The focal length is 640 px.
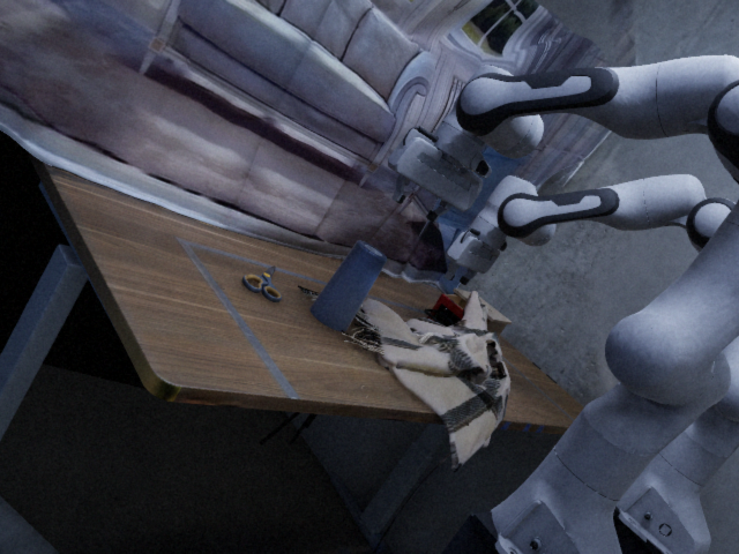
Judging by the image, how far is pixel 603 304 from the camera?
196.1cm

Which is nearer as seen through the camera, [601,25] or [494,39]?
[494,39]

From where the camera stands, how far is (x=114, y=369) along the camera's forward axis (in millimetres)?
1723

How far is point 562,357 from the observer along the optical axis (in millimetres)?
2004

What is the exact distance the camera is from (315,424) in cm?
260.9

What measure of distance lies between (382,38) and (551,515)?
3.740ft

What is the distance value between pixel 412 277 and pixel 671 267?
78.5cm

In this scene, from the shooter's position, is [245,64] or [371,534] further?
[371,534]

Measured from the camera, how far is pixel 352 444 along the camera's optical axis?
2.460 metres

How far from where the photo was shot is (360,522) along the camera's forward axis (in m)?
2.285

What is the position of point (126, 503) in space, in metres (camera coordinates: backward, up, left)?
(-1.799, -0.631, 0.674)

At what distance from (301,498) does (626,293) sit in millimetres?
1310

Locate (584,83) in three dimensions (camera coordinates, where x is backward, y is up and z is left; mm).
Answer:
(-922, 285, -317)

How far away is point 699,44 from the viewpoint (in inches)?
77.27

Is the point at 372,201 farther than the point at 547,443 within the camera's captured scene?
No

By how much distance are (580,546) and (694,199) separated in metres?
0.787

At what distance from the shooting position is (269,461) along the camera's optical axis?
2.359 m
